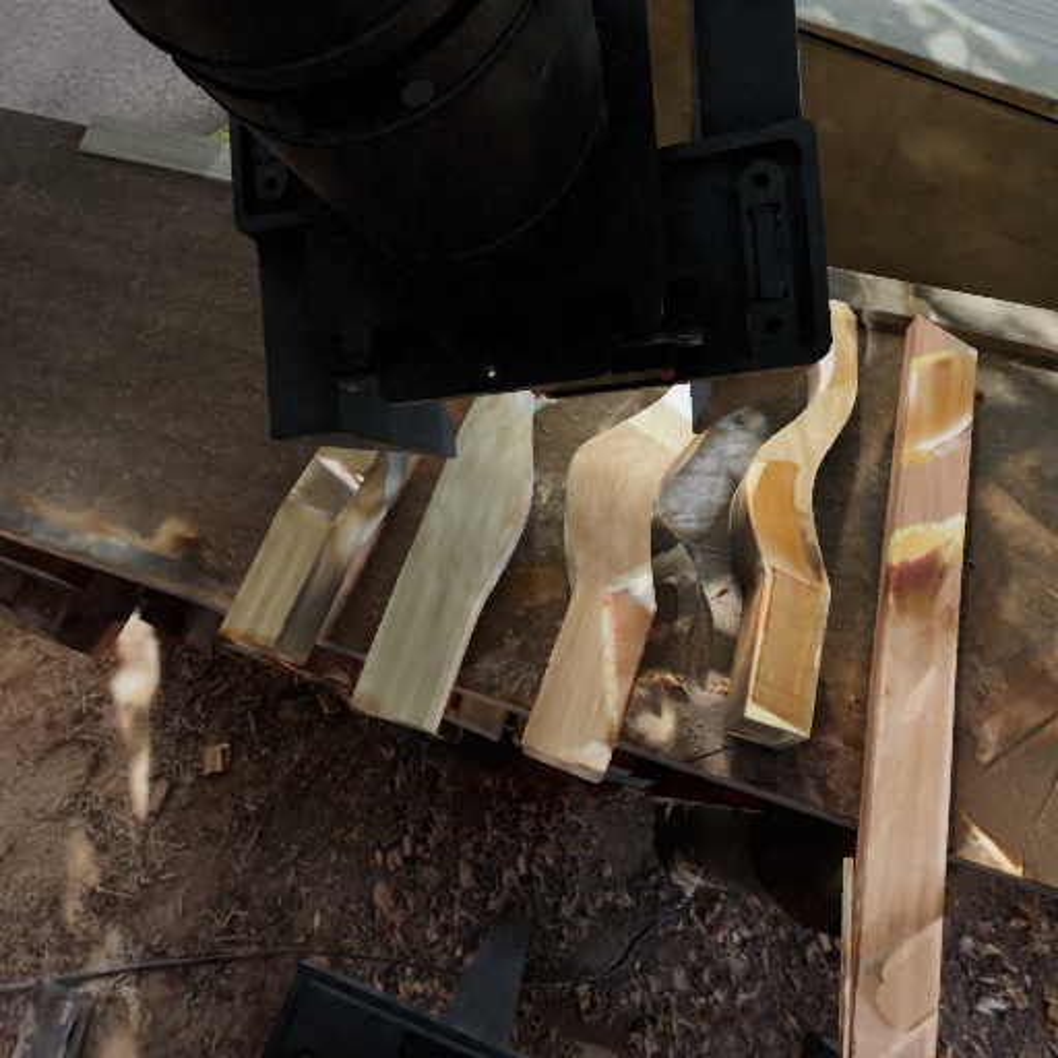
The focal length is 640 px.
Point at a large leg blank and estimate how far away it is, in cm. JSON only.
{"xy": [482, 492], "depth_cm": 46.9}
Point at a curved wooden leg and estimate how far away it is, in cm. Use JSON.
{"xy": [313, 565], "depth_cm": 46.7}
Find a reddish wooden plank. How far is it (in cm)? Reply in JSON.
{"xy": [901, 862], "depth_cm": 40.4}
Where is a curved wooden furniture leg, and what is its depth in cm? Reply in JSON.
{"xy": [771, 674], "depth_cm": 41.8}
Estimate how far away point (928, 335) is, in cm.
57.2
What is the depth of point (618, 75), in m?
0.12
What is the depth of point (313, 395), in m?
0.16
